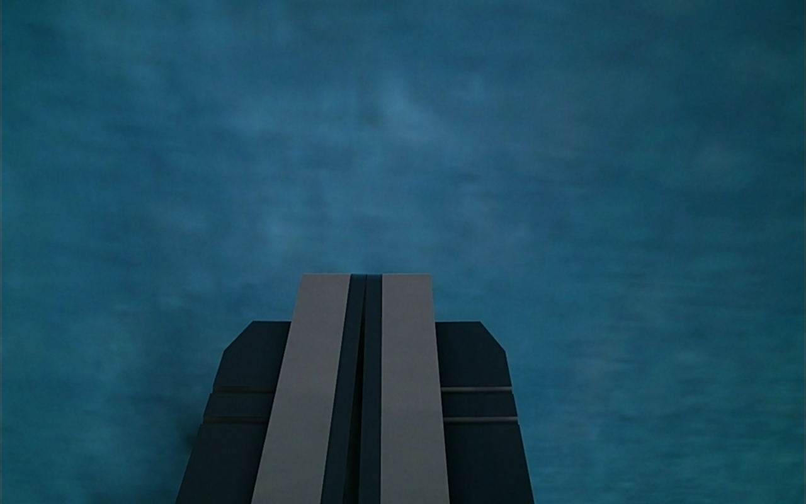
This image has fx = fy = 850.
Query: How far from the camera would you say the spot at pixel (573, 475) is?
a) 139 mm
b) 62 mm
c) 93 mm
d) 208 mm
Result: d)
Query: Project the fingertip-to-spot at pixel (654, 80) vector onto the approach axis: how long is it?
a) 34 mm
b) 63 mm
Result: b)
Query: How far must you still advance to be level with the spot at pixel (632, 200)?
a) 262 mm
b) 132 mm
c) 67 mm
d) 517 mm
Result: c)
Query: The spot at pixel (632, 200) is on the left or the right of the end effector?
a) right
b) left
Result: a)
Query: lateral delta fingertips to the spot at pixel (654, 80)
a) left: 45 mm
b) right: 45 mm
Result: b)
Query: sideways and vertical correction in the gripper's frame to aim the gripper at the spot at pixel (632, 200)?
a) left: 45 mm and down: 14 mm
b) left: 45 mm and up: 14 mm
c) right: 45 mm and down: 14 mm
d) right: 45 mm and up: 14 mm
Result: c)
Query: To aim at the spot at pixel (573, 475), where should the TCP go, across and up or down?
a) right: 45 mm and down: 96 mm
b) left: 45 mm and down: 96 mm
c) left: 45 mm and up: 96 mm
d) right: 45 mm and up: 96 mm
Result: a)
